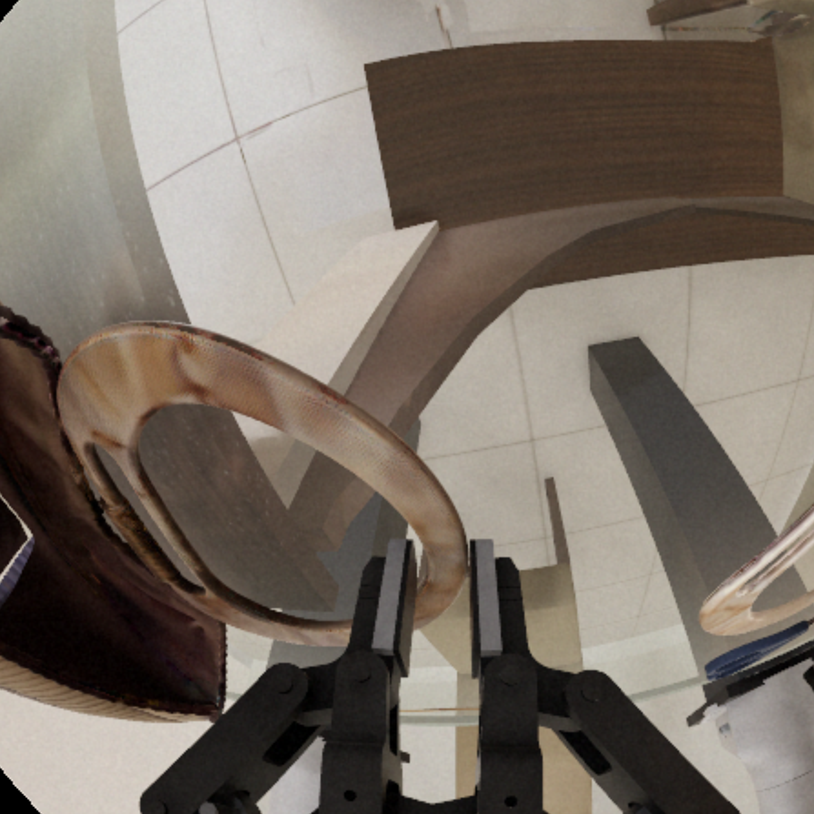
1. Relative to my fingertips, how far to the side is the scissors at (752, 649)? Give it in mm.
I'd say 236 mm right.
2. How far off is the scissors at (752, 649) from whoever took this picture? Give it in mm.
Its depth is about 219 mm.
